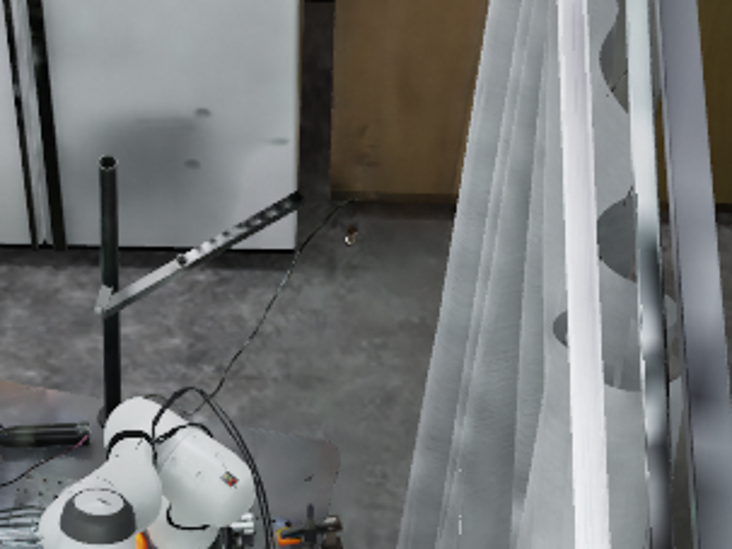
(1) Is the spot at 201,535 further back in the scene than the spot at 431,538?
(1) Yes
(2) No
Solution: 2
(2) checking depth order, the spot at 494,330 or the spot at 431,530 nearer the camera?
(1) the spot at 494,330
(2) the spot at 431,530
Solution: 1
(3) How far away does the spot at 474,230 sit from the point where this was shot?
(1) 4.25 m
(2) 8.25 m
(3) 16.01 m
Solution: 1
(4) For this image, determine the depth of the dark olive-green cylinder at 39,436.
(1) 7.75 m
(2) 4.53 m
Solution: 2
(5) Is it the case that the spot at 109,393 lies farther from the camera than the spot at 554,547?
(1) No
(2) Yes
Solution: 2
